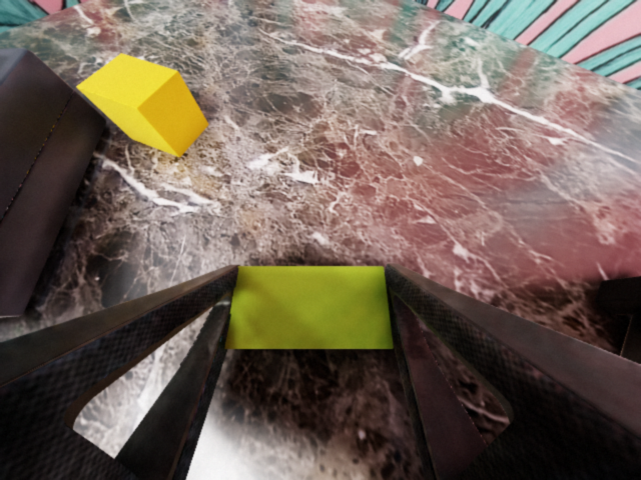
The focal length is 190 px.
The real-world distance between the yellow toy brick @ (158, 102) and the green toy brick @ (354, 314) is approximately 14 centimeters.
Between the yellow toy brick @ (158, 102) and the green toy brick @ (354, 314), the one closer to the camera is the green toy brick.
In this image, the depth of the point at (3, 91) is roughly 9 centimeters.
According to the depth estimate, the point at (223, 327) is 7 centimeters from the camera.
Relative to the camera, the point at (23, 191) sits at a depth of 9 centimeters.
